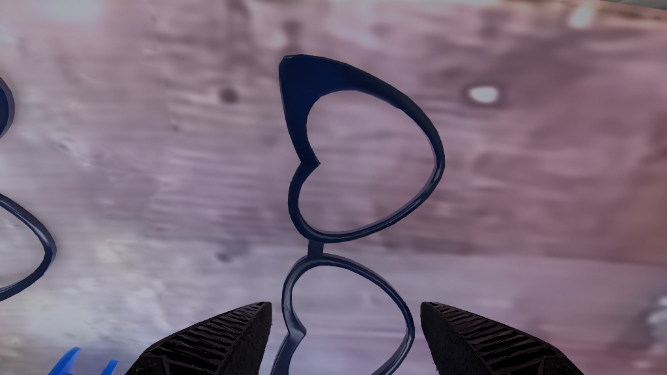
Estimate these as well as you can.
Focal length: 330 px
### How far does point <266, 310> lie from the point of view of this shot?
0.132 metres

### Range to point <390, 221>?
0.129 metres

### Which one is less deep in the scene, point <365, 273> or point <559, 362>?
point <559, 362>

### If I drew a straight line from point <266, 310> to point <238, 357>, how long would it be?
0.033 metres

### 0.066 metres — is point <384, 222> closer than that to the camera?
no

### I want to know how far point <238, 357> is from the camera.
0.100 metres

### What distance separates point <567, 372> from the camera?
0.087 metres

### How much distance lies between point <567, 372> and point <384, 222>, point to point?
0.069 metres

